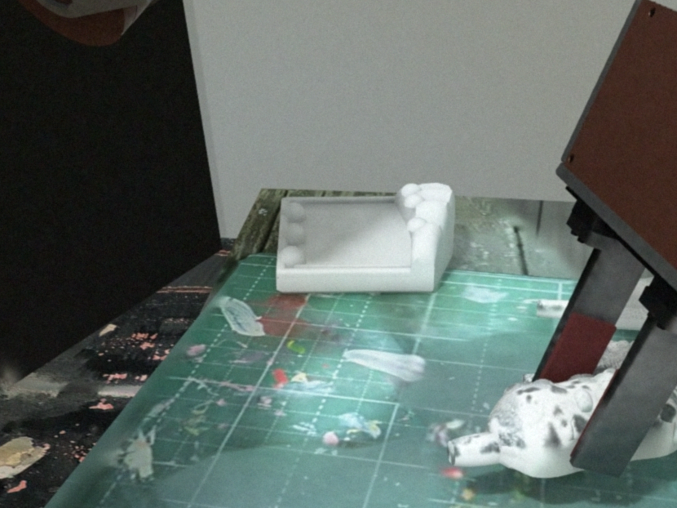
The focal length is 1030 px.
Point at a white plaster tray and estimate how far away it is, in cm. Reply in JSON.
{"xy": [424, 222], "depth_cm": 63.3}
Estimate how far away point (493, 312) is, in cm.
61.0
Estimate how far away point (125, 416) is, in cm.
51.4
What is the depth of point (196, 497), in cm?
45.4
